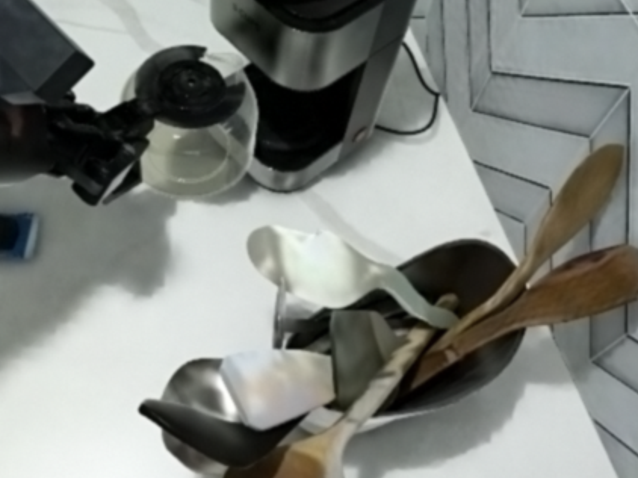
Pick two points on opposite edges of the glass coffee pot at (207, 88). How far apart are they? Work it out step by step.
Actual size: about 13.4 cm
Edges: (156, 53), (190, 199)
Apparent size = sqrt((190 - 156)^2 + (199 - 53)^2) = 150 px
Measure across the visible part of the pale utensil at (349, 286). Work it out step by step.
Actual size: about 4.5 cm
Edges: (338, 308), (365, 255)
Apparent size = sqrt((365 - 338)^2 + (308 - 255)^2) = 59 px
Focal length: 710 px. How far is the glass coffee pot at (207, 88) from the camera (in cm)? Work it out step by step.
Distance from the camera = focal length * actual size / apparent size = 710 * 13.4 / 150 = 63.4 cm
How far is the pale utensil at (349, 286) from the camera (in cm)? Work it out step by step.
Distance from the camera = focal length * actual size / apparent size = 710 * 4.5 / 59 = 54.2 cm
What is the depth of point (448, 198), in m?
0.787
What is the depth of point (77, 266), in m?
0.673
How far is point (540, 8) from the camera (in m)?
0.657
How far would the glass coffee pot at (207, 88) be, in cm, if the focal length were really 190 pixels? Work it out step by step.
Distance from the camera = focal length * actual size / apparent size = 190 * 13.4 / 150 = 17.0 cm
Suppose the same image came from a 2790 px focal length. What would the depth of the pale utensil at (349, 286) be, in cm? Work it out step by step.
Distance from the camera = focal length * actual size / apparent size = 2790 * 4.5 / 59 = 212.8 cm
